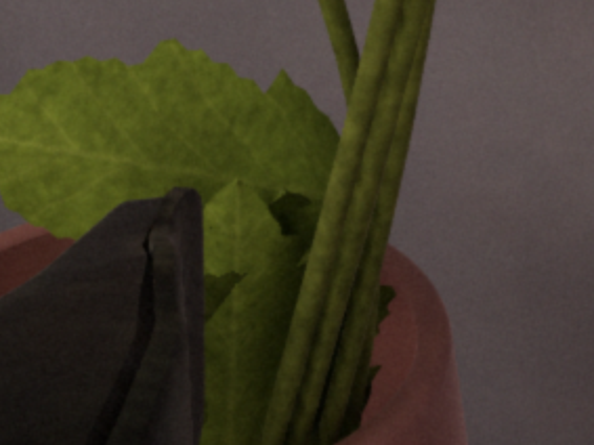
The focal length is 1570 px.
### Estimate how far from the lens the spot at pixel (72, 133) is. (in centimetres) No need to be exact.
18 centimetres

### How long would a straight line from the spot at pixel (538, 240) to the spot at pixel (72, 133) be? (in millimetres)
372 millimetres

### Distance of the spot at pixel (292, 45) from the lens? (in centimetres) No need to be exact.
58 centimetres

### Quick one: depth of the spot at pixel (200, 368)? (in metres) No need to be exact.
0.09 metres

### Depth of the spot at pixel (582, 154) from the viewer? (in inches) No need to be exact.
20 inches

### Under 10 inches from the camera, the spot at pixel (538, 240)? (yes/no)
No

